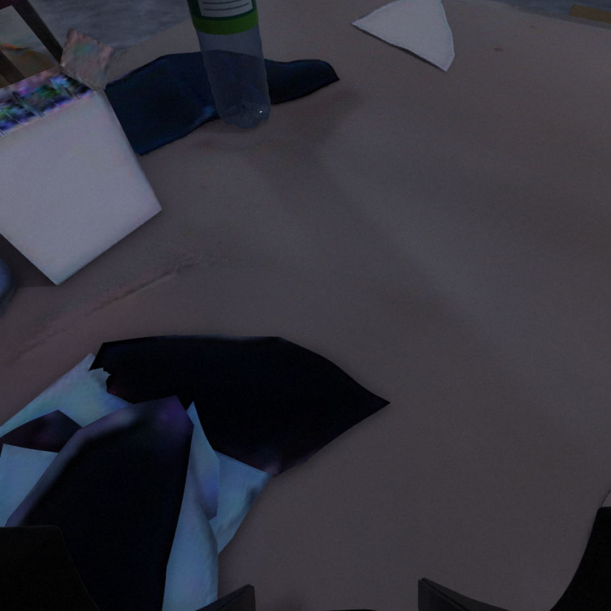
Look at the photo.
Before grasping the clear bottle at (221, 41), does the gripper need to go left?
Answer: Yes.
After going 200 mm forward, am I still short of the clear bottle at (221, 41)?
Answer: Yes.
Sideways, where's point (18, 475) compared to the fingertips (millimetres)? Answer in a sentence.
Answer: Relative to the jaws, the side-to-side position of point (18, 475) is 176 mm to the left.
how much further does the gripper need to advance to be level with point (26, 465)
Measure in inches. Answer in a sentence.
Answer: The remaining forward travel before the fingers are even with point (26, 465) is 3.3 in.
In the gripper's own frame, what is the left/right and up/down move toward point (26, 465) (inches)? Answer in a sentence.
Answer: The sideways and vertical offset from the gripper's axis to point (26, 465) is 6.8 in to the left and 0.4 in down.
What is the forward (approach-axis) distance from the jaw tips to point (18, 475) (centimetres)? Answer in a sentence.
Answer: Looking down the gripper's axis, the fingertips are behind point (18, 475) by 8.0 cm.
